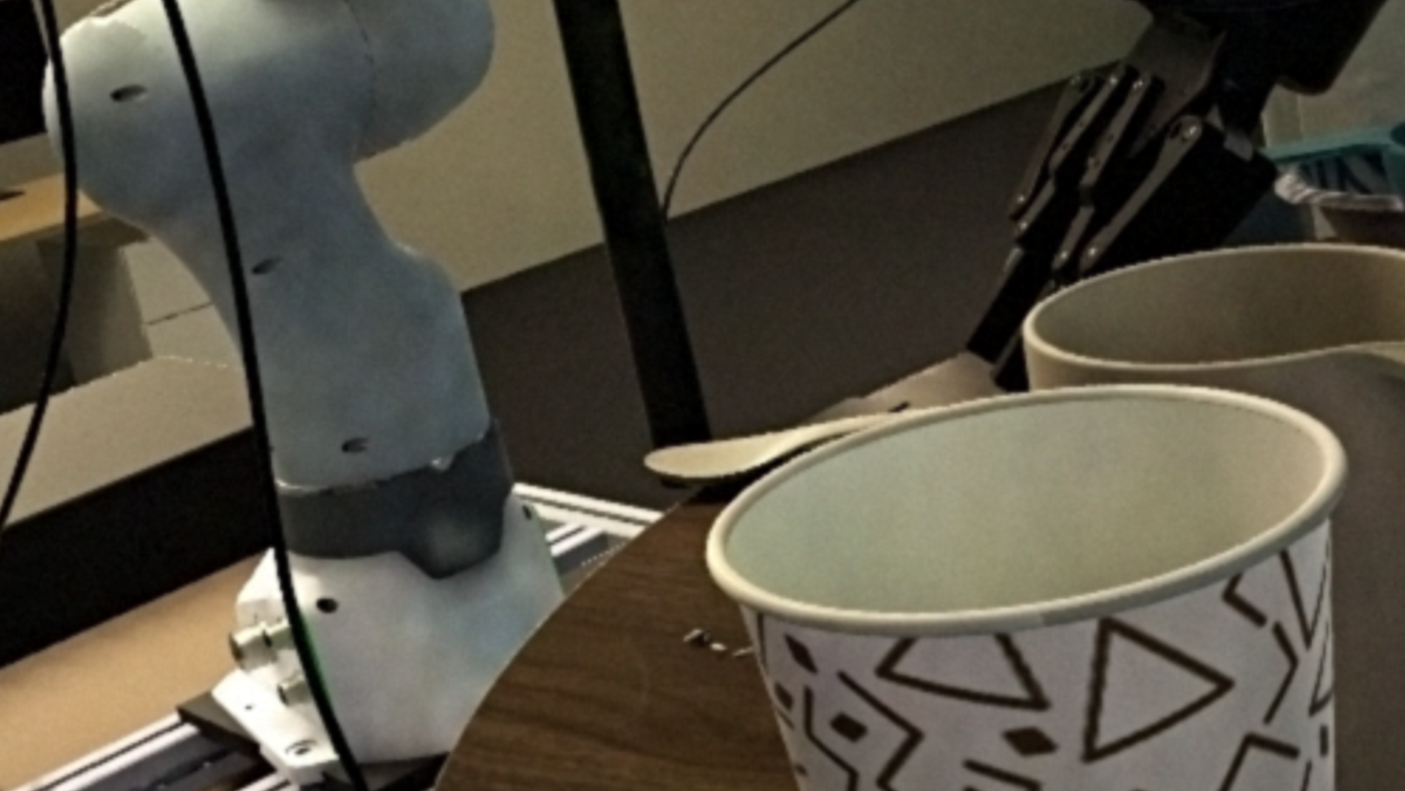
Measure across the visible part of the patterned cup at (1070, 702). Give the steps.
Real span ~ 7.3 cm
Edge pixels: (772, 702), (1333, 702)
Apparent span = 1333 - 772 = 561 px
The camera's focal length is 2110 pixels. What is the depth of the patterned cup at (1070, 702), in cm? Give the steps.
Distance from the camera = focal length * real span / apparent span = 2110 * 7.3 / 561 = 27.5 cm
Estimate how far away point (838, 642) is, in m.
0.27
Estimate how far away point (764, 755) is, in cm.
48.9
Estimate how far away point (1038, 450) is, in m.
0.33
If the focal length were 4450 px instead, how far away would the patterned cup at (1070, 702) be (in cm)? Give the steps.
Distance from the camera = focal length * real span / apparent span = 4450 * 7.3 / 561 = 57.9 cm
